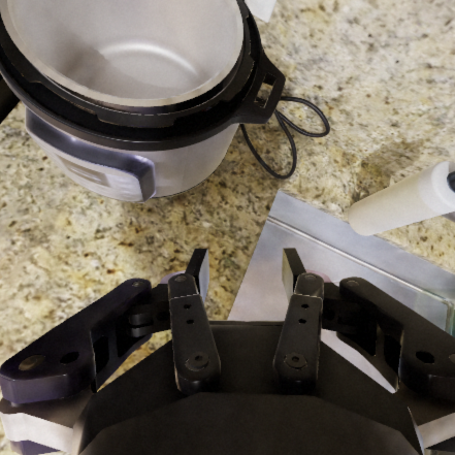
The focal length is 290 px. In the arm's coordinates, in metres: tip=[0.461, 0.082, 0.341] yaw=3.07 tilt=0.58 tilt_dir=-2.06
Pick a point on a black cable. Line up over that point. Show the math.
Black cable: at (279, 115)
Spot straight below the gripper: (202, 280)
Offset right in the picture ≈ 0.118 m
Offset up in the picture ≈ 0.278 m
Picture right, in the arm's axes = (cos(yaw), sin(yaw)) = (cos(3.07), sin(3.07)) = (-0.997, 0.072)
Picture up, in the arm's axes = (-sin(yaw), cos(yaw)) = (-0.072, -0.997)
Move = offset right × picture right + offset up × picture up = 0.118 × (-0.997, 0.072) + 0.278 × (-0.072, -0.997) = (-0.138, -0.269) m
Target = tip + move = (0.461, 0.082) + (-0.138, -0.269) = (0.323, -0.187) m
Distance to move = √((-0.138)² + (-0.269)²) = 0.302 m
Lined up to begin with (within 0.02 m)? 0.302 ≥ 0.02, so no
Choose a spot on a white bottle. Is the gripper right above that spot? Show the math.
White bottle: at (404, 204)
Spot straight below the gripper: (202, 280)
Offset right in the picture ≈ 0.247 m
Offset up in the picture ≈ 0.094 m
Picture right, in the arm's axes = (cos(yaw), sin(yaw)) = (cos(3.07), sin(3.07)) = (-0.997, 0.072)
Picture up, in the arm's axes = (-sin(yaw), cos(yaw)) = (-0.072, -0.997)
Move = offset right × picture right + offset up × picture up = 0.247 × (-0.997, 0.072) + 0.094 × (-0.072, -0.997) = (-0.253, -0.076) m
Target = tip + move = (0.461, 0.082) + (-0.253, -0.076) = (0.208, 0.006) m
Distance to move = √((-0.253)² + (-0.076)²) = 0.264 m
Lined up (within 0.02 m)? 0.264 ≥ 0.02, so no
